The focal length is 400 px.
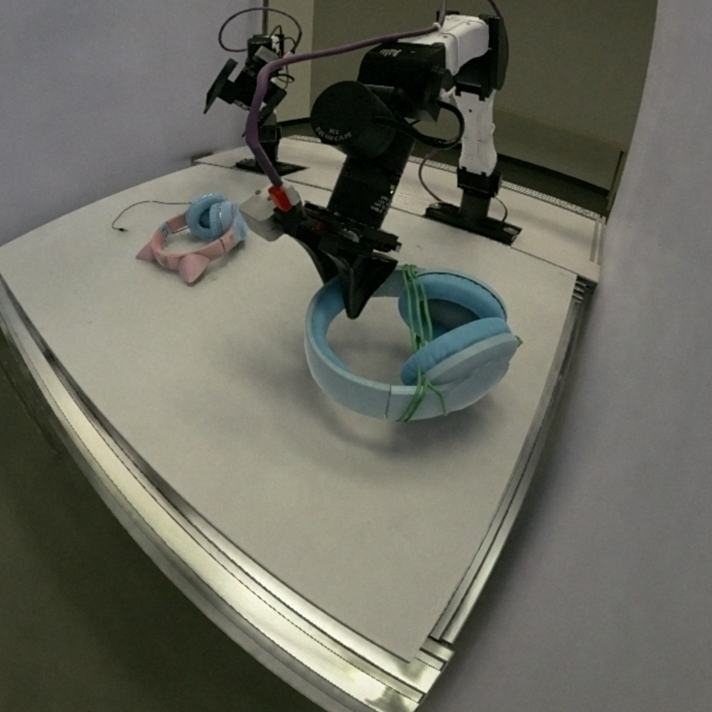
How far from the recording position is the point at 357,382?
317 mm

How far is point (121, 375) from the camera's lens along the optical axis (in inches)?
16.15

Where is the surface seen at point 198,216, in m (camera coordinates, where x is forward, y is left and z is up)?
(0.633, 0.275, 0.243)

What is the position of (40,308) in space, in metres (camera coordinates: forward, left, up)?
(0.496, 0.502, 0.071)

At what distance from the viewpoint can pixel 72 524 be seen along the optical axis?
0.937 m

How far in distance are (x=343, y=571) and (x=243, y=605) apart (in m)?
0.083

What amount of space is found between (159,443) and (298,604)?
19.9cm

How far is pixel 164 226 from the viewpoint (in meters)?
0.632

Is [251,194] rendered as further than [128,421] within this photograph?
Yes

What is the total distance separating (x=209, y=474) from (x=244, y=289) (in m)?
0.303

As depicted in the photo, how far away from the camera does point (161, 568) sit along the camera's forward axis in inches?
10.62

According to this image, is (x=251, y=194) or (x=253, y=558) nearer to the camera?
(x=253, y=558)

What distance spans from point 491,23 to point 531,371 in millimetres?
463

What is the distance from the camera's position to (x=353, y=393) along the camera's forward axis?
1.069ft

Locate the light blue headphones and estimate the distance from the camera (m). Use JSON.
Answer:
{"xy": [427, 298], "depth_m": 0.397}

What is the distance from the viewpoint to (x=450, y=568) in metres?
0.281

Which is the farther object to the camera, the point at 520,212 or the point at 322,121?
the point at 520,212

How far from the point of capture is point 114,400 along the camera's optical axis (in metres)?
0.381
